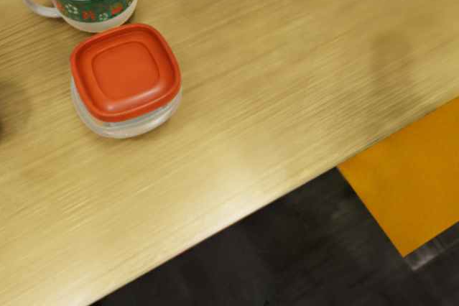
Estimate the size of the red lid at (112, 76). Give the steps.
Real span ≈ 11.2 cm
Opposite edges: (77, 91), (173, 53)
Span in the image = √((173 - 77)² + (91 - 53)²) = 103 px
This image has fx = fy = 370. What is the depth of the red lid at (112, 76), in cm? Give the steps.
Distance = focal length · real span / span in the image = 370 · 11.2 / 103 = 40.2 cm
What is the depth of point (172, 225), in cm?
42.6
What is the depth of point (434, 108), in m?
0.479
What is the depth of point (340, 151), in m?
0.458
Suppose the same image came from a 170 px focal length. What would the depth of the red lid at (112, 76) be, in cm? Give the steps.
Distance = focal length · real span / span in the image = 170 · 11.2 / 103 = 18.5 cm
